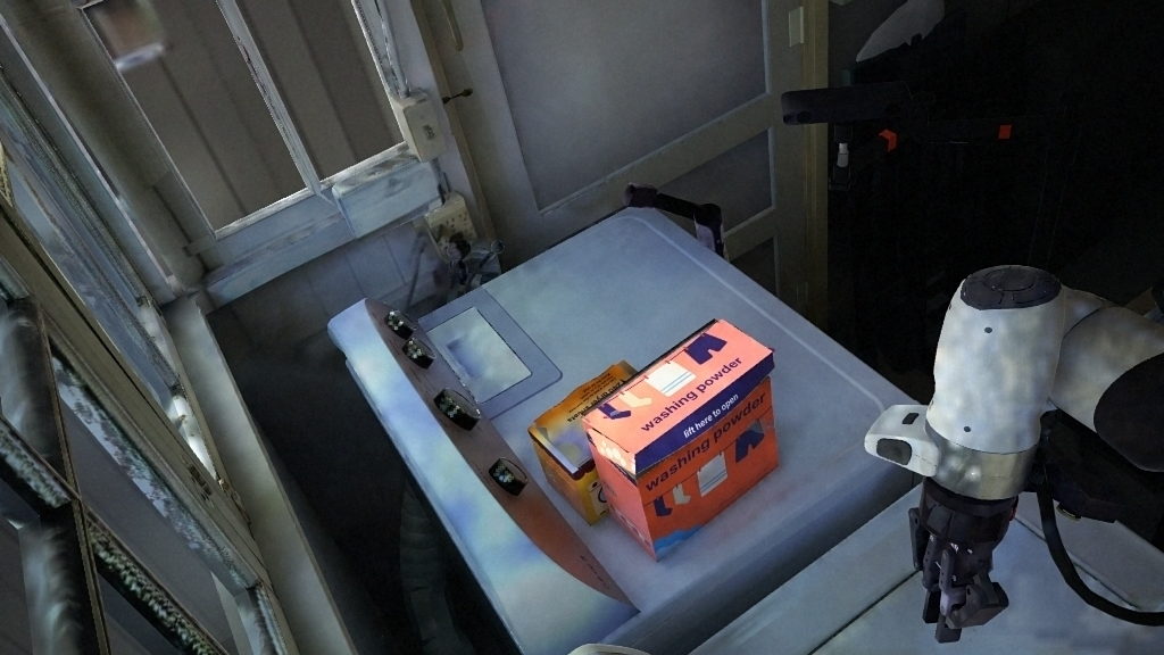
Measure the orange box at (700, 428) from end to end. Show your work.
Real span: about 26.4 cm
Endpoints: (606, 497), (770, 378)
Span in pixels = sqrt((770 - 606)^2 + (497 - 378)^2) = 203 px
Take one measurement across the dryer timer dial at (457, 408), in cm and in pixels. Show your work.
Real span: about 6.8 cm
Endpoints: (440, 392), (476, 425)
Span in pixels = sqrt((476 - 440)^2 + (425 - 392)^2) = 49 px
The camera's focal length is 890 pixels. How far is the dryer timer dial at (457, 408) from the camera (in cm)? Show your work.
Depth = focal length * real span / span in pixels = 890 * 6.8 / 49 = 123.5 cm
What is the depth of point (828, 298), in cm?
253.2
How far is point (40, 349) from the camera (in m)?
0.64
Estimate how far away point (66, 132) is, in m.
1.28
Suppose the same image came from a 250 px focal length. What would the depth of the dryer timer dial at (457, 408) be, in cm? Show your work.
Depth = focal length * real span / span in pixels = 250 * 6.8 / 49 = 34.7 cm
